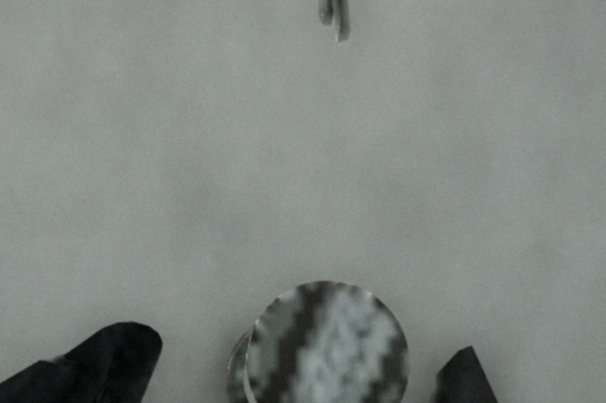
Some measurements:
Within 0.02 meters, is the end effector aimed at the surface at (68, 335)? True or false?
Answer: False.
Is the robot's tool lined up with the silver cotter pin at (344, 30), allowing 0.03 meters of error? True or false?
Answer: False.
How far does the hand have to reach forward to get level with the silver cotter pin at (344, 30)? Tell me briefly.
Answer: It's 0.017 meters.
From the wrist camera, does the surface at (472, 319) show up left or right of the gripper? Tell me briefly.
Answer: Right, no doubt.
